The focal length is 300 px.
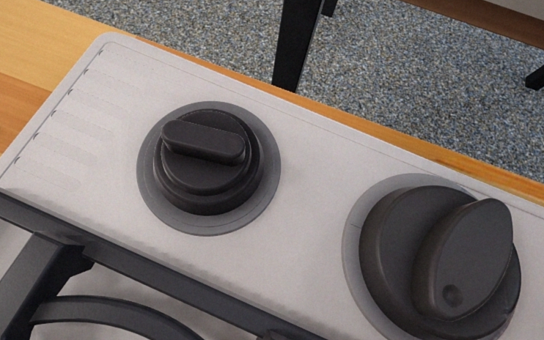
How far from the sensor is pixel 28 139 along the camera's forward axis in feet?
0.341

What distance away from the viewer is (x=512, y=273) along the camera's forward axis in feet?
0.302

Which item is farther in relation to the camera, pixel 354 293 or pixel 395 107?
pixel 395 107

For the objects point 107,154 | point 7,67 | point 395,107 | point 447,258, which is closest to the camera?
point 447,258

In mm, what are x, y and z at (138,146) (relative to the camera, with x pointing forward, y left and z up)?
(107, 48, 8)

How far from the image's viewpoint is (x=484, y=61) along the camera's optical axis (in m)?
0.868

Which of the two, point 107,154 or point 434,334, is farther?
point 107,154

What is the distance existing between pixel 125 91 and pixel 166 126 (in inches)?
1.64

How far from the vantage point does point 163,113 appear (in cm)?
11.2

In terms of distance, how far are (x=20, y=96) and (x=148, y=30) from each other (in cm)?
78.9

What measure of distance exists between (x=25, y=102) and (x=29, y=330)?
0.091 meters

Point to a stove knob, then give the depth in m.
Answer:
[211,181], 0.090 m

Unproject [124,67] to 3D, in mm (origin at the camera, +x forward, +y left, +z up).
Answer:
(117, 58, 40)

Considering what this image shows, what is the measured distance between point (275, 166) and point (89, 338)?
76mm

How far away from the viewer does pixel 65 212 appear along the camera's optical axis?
0.320 feet

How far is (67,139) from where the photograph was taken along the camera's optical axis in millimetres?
105

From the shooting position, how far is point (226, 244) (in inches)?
3.90

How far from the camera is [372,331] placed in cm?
9.5
